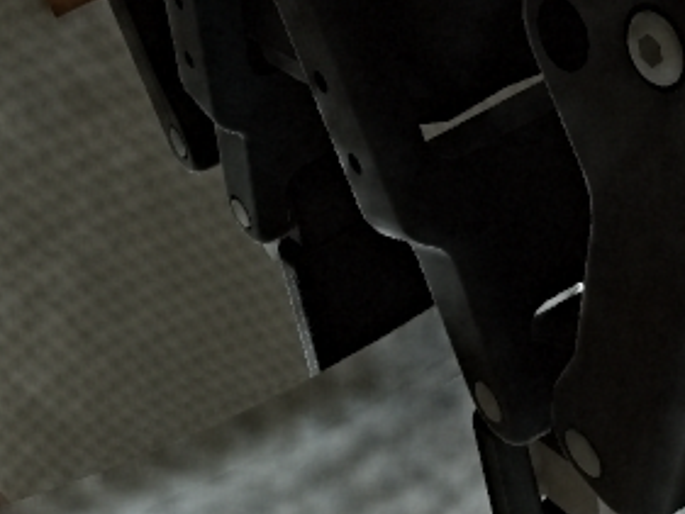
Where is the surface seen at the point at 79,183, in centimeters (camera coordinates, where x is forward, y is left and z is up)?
(55.2, 11.8, 3.3)

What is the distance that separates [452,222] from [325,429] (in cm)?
5.0

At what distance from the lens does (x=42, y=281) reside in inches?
21.98

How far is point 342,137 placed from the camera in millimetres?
127

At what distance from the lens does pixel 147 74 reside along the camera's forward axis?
191 mm

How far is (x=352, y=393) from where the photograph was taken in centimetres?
16.7

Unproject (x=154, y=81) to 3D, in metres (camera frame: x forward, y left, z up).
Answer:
(0.190, 0.029, 0.027)

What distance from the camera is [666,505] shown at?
0.12 metres

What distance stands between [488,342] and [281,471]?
0.05 m

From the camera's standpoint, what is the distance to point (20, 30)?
51.7cm

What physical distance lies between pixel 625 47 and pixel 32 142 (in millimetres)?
474

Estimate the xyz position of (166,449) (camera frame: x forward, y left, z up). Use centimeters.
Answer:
(16.4, 2.3, -2.6)

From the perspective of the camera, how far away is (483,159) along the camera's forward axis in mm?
127

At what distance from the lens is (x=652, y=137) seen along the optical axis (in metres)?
0.09

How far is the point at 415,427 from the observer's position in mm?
175
